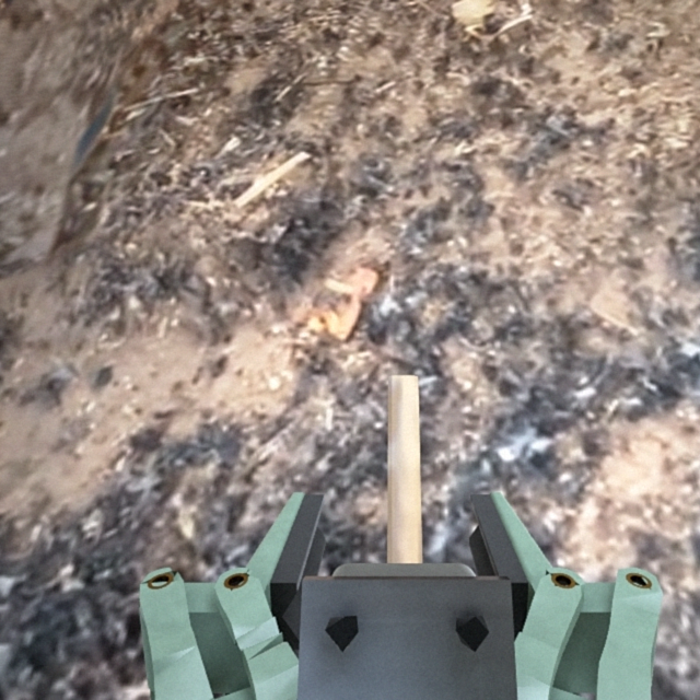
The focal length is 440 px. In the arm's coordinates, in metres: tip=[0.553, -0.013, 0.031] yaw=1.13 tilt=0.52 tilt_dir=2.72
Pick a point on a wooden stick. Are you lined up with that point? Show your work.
Wooden stick: at (399, 450)
Spot straight below the gripper: (397, 512)
Offset right in the picture ≈ 0.001 m
Offset up in the picture ≈ 0.027 m
Picture right, in the arm's axes = (cos(yaw), sin(yaw)) = (cos(1.13), sin(1.13)) = (0.427, 0.904)
Picture up, in the arm's axes = (-sin(yaw), cos(yaw)) = (-0.904, 0.427)
Move = offset right · picture right + offset up · picture up = 0.001 · (0.427, 0.904) + 0.027 · (-0.904, 0.427) = (-0.024, 0.012) m
New position = tip + move = (0.553, -0.013) + (-0.024, 0.012) = (0.529, -0.001) m
Length of the move = √((-0.024)² + 0.012²) = 0.027 m
Lined up (within 0.02 m)? 0.027 ≥ 0.02, so no
